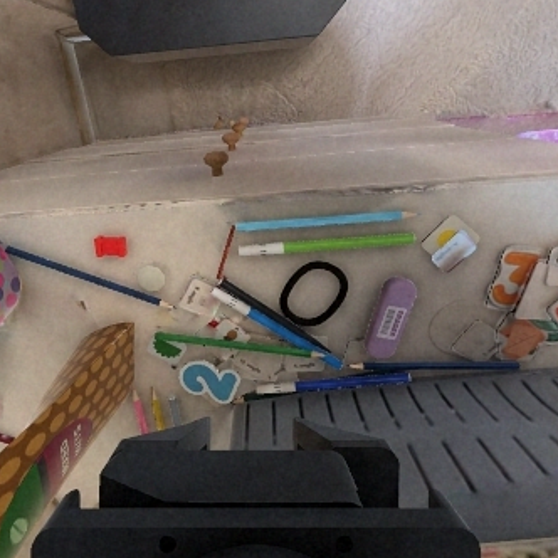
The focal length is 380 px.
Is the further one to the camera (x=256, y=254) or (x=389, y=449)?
(x=256, y=254)

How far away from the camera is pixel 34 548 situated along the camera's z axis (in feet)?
0.286

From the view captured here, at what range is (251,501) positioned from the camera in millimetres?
97

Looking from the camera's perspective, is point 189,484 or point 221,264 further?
point 221,264

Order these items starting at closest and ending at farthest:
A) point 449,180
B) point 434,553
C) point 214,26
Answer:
point 434,553 → point 449,180 → point 214,26

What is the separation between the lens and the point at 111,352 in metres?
0.337

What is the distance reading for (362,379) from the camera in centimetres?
40.1

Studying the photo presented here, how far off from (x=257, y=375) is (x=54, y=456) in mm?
190

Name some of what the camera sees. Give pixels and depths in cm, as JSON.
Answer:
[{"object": "black ring", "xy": [333, 306], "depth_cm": 36.8}, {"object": "nut bag", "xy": [56, 424], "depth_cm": 27.1}]

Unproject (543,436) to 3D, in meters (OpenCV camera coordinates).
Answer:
(0.217, 0.127, 0.349)

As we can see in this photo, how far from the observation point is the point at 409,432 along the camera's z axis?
35.9 centimetres

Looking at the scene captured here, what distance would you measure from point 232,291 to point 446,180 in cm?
21.9

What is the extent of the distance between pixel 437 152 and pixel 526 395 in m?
0.279

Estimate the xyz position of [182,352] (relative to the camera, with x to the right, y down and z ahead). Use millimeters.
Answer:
(-102, 73, 389)

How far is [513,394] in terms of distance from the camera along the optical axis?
1.290 feet

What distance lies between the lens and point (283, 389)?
0.400 meters

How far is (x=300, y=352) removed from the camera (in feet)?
1.239

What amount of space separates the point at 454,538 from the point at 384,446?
3.1cm
